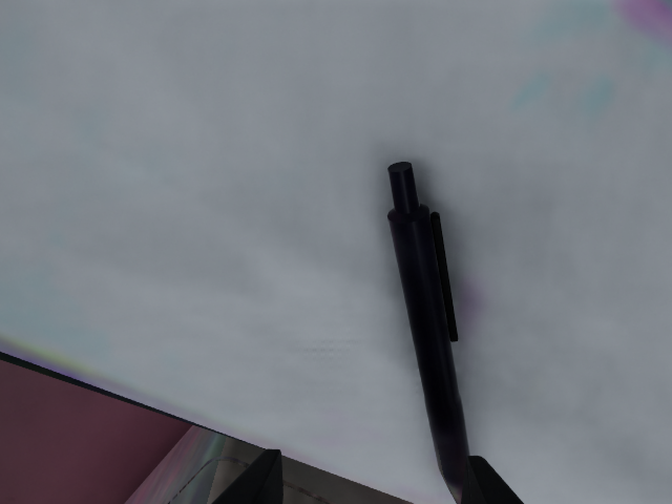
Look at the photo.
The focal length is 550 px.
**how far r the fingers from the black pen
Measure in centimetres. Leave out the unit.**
4.1

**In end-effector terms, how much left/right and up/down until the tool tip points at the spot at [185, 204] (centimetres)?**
left 4.4, up 4.3

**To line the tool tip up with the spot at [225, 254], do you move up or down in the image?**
up

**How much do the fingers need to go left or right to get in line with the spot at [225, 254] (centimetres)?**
left 3.7

